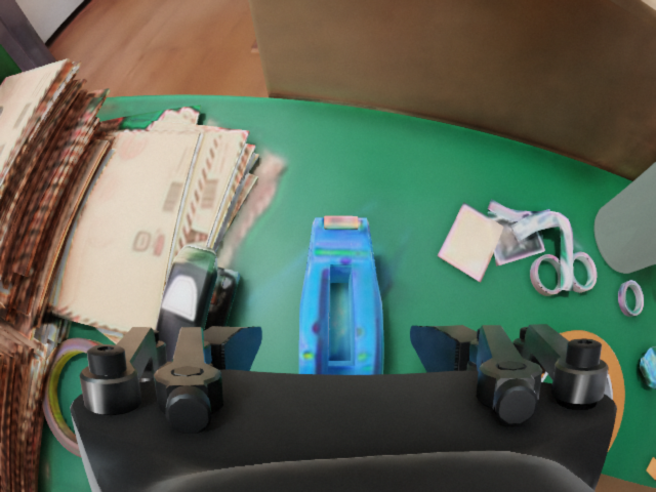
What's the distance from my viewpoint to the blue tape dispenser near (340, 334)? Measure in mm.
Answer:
217 millimeters
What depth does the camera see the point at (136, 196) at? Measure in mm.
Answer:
239 millimeters
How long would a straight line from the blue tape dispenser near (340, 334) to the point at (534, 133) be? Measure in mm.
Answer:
270 millimeters
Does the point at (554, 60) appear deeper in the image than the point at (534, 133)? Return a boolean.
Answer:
false
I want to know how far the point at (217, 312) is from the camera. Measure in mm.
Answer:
223 millimeters
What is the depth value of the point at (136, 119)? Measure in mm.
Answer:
282 millimeters
